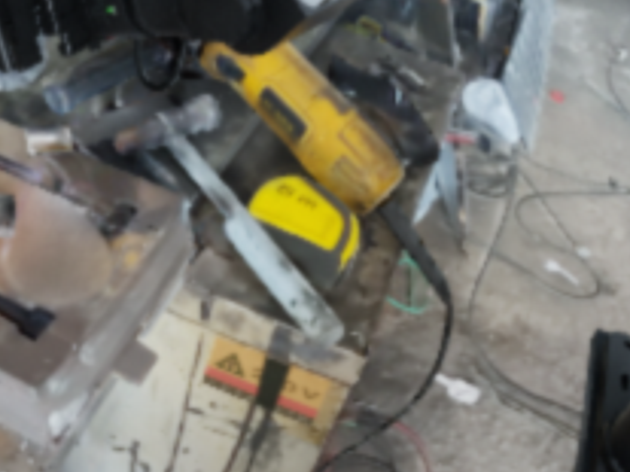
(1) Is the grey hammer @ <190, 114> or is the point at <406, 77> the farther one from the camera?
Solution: point at <406, 77>
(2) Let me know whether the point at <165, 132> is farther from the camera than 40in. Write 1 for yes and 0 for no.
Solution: 0
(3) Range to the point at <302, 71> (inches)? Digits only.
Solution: 24.1
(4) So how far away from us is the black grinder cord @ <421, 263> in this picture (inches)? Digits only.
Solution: 24.9
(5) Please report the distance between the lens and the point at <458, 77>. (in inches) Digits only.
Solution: 34.4
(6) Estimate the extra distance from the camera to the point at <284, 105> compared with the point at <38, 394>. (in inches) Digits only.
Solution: 8.9
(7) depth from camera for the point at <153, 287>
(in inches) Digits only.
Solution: 19.2
